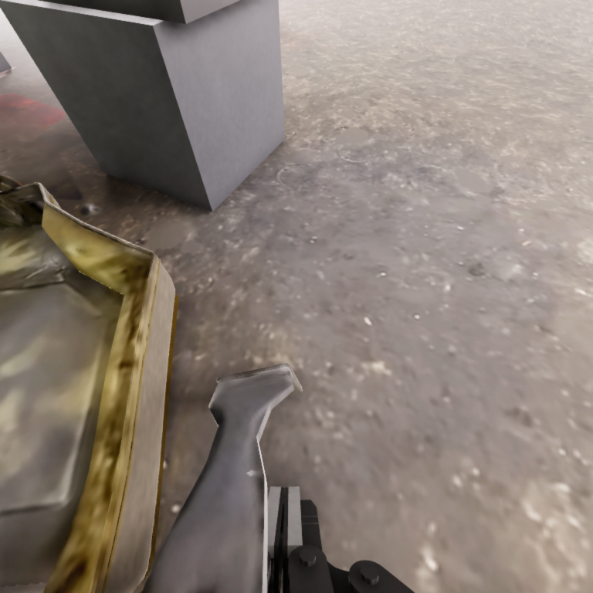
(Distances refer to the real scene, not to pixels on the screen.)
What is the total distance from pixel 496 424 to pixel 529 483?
0.095 feet

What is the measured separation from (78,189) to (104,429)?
0.267 metres

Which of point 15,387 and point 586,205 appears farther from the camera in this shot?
point 586,205

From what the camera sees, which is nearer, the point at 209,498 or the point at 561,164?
the point at 209,498

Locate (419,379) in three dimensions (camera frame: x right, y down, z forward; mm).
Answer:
(76, 51, 177)

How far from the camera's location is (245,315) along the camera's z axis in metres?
0.205

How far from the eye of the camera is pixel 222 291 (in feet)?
0.710

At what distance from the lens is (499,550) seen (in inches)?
5.21

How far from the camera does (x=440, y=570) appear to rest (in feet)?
0.424

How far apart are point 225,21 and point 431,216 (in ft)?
0.710

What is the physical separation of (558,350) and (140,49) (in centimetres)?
32.1

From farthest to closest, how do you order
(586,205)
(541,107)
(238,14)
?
(541,107) → (586,205) → (238,14)

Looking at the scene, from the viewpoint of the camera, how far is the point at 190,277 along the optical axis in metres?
0.224

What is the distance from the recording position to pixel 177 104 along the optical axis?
0.189 meters

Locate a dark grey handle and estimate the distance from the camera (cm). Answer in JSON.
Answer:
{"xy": [242, 402], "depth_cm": 12.2}

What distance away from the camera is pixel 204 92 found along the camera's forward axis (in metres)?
0.204

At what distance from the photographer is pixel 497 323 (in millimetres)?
198

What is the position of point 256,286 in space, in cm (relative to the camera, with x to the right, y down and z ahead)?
(-3.0, -0.8, 21.9)
